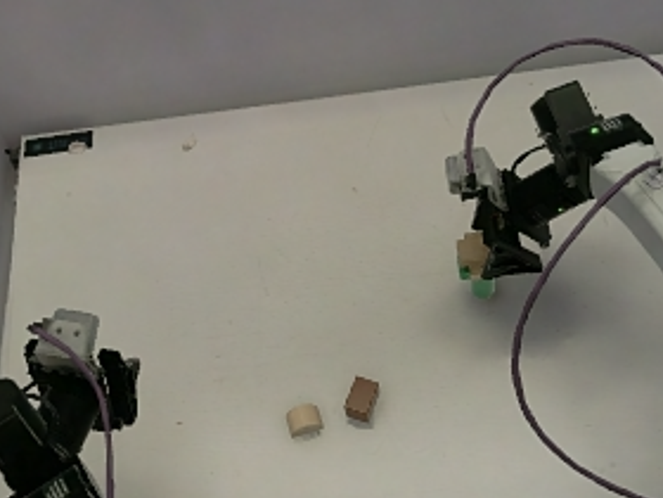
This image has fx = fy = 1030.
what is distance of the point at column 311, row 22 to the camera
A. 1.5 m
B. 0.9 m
A
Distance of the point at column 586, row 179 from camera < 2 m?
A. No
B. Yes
B
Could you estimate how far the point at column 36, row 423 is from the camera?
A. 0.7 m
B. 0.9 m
B
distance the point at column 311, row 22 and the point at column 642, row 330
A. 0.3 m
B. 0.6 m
B
